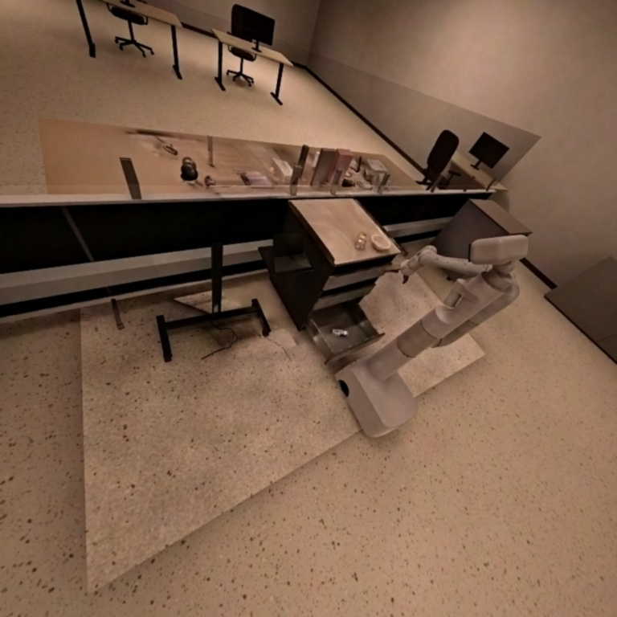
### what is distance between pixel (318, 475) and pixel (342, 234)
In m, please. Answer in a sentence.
I get 1.53m.

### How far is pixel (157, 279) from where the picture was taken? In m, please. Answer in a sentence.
The camera is 1.74m from pixel (157, 279).

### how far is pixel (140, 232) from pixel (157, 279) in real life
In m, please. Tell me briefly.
Estimated: 0.43m.

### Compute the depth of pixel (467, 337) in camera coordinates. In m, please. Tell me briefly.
Maybe 2.70m.

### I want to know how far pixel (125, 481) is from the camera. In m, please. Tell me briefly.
Looks like 1.21m.

